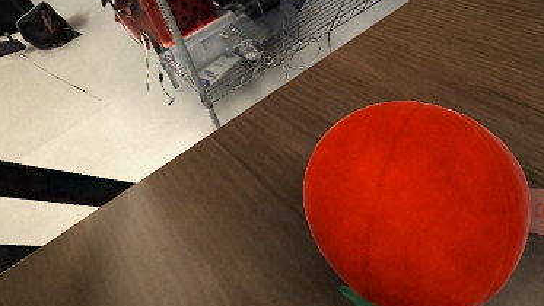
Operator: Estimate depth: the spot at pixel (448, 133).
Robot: 7.7 cm
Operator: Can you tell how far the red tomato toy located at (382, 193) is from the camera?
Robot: 7.4 cm
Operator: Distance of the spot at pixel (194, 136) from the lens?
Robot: 132.1 cm
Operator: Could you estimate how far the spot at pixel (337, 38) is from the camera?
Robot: 153.7 cm
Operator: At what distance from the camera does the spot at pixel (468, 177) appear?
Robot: 7.2 cm
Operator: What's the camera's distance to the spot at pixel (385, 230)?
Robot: 7.3 cm
